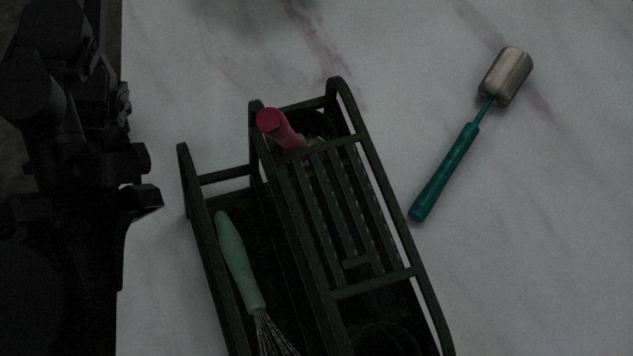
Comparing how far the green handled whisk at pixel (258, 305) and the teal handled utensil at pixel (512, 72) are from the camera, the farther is the teal handled utensil.
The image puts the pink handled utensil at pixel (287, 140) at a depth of 86 centimetres.
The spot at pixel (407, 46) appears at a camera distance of 128 centimetres.
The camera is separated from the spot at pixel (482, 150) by 121 centimetres.
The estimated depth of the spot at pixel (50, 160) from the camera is 89 centimetres.
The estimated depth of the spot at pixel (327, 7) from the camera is 131 centimetres.
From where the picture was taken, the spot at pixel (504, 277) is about 113 centimetres away.
